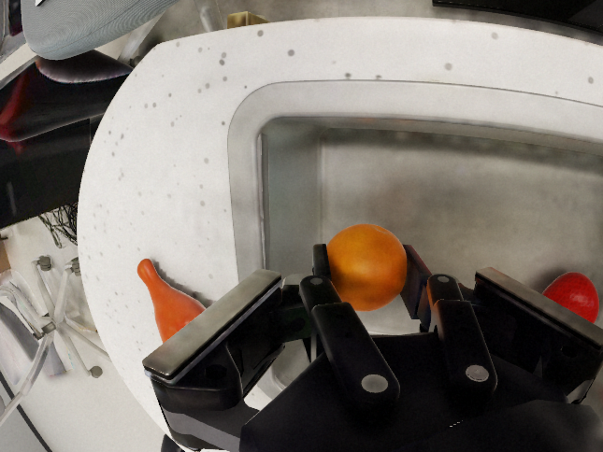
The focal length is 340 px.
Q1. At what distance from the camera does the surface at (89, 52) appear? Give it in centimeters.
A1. 64.2 centimeters

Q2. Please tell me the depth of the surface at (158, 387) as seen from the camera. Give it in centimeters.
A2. 7.3 centimeters

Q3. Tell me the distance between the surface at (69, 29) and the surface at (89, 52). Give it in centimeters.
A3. 41.6 centimeters

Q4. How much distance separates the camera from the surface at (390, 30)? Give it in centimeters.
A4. 11.3 centimeters

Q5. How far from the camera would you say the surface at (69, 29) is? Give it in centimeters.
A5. 32.1 centimeters

